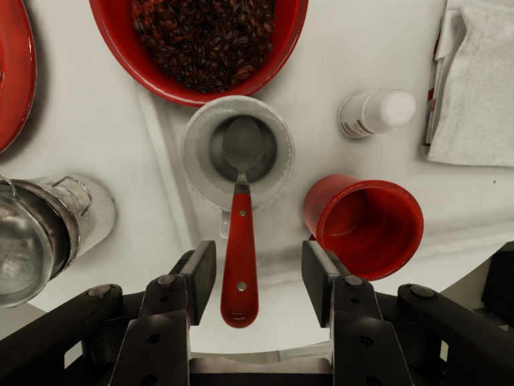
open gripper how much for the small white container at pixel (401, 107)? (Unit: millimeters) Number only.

37

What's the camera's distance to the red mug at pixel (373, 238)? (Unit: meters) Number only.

0.241

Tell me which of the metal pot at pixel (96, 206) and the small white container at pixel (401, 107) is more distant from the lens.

metal pot

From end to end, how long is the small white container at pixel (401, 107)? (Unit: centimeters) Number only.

7.7

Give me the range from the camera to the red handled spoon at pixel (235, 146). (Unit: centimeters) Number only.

22.5

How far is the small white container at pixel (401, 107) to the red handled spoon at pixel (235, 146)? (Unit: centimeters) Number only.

14.4

